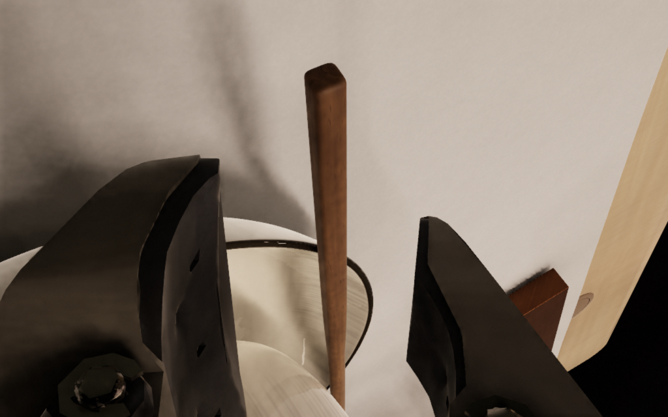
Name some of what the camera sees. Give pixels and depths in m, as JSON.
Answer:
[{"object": "brown chopstick", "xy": [323, 88], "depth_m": 0.132}]

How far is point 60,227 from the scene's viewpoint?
18.6 centimetres

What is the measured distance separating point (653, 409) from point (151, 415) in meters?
1.70

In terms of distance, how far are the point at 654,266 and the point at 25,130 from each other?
174.5 centimetres

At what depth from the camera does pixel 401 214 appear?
0.28 metres

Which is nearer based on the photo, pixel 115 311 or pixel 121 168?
pixel 115 311

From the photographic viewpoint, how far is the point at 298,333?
0.27 m

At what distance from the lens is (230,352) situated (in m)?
0.13

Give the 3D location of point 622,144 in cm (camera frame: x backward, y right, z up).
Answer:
(-33.2, 12.9, 2.9)

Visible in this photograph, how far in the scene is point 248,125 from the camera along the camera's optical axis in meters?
0.19

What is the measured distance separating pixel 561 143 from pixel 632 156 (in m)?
0.14

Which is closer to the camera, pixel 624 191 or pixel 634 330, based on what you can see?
pixel 624 191

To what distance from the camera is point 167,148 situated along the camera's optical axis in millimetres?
184

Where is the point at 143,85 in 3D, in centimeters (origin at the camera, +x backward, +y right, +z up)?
(-16.4, -4.2, 2.7)

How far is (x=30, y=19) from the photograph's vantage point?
13.8 centimetres

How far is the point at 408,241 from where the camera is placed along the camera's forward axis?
29.7 cm

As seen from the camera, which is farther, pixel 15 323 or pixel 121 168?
pixel 121 168

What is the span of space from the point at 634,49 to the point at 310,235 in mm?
135
